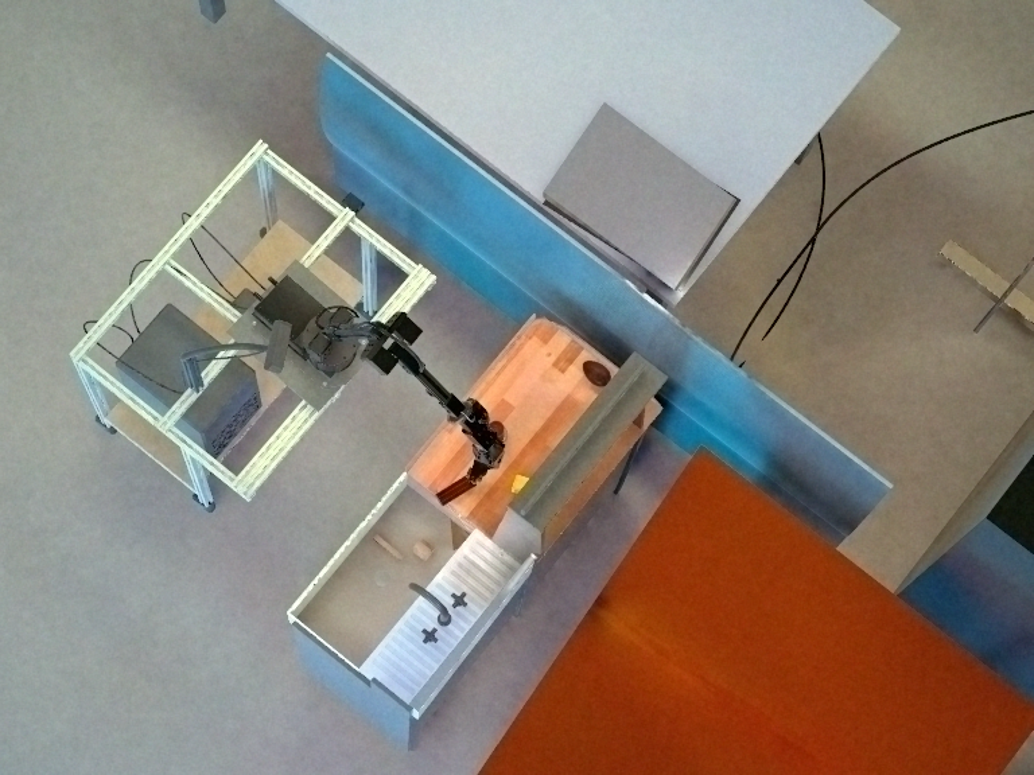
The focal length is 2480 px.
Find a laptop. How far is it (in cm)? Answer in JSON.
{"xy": [632, 215], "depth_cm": 453.0}
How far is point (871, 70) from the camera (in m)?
5.399
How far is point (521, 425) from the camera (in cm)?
460.5
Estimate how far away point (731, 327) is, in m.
5.236
